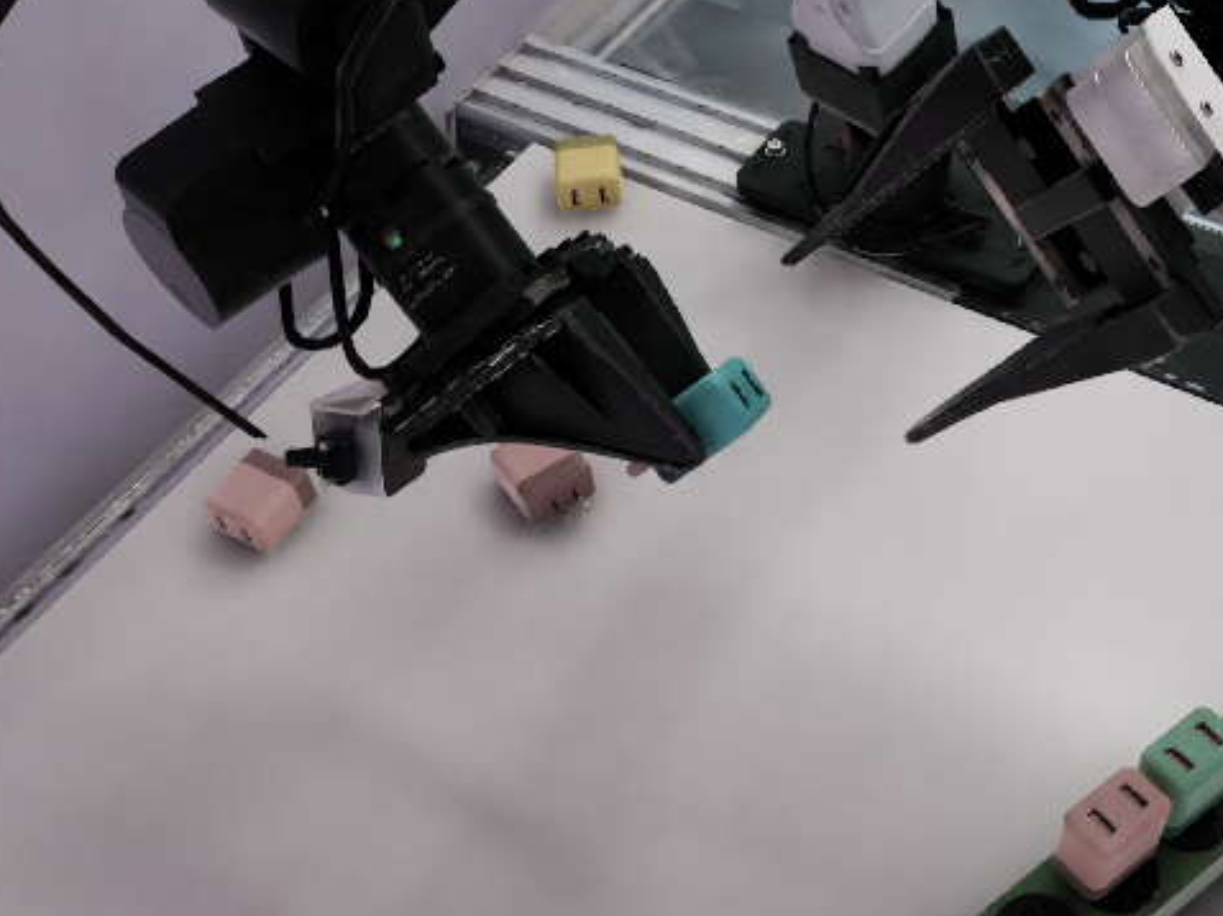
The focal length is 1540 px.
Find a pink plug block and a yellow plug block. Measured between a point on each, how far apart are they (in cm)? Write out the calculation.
Pink plug block: pixel (1137, 807), depth ≈ 62.6 cm
Yellow plug block: pixel (592, 165), depth ≈ 97.6 cm
Difference across the image ≈ 42.0 cm
Depth difference = 97.6 − 62.6 = 35.0 cm
Straight-line distance = √(difference across the image² + depth difference²) = √(42.0² + 35.0²) = 54.7 cm
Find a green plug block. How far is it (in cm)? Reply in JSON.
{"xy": [1193, 763], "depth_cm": 63.5}
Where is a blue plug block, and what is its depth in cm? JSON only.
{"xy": [738, 400], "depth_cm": 59.8}
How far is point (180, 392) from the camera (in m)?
0.954
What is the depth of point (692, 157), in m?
1.014
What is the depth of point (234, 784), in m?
0.751
